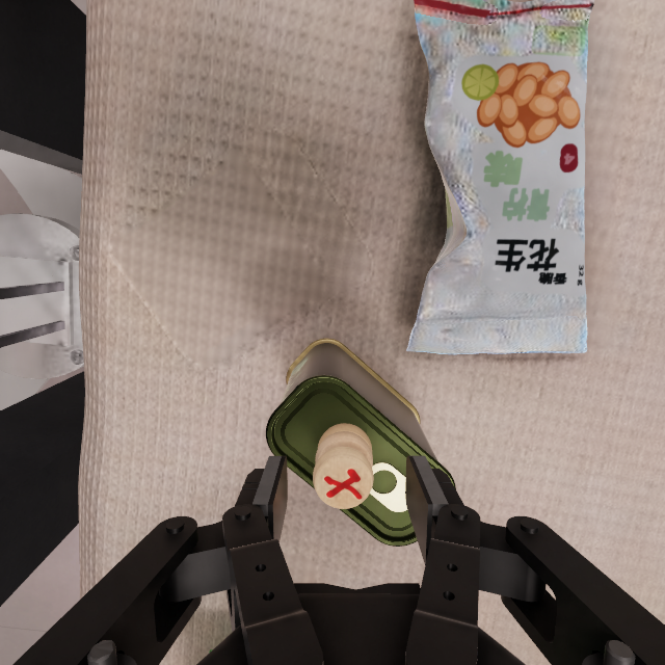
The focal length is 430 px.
Could you estimate how far the white snack bag at pixel <517, 217> is from the camera? -> Around 23.4 cm.
Could you estimate how far point <482, 173> is from the camera? -> Around 23.1 cm.
Could you estimate how far point <401, 521> is from the camera? -> Around 21.2 cm.
Could you estimate how far point <469, 237> is from the camera? -> Around 22.1 cm.
Could you estimate how far point <450, 47> is from the camera? -> Around 22.4 cm.
Could you estimate how far point <485, 635> is from the camera? -> Around 9.1 cm.
Estimate the true distance between the white snack bag at pixel <517, 217> and point <482, 173>. -> Around 3.1 cm.
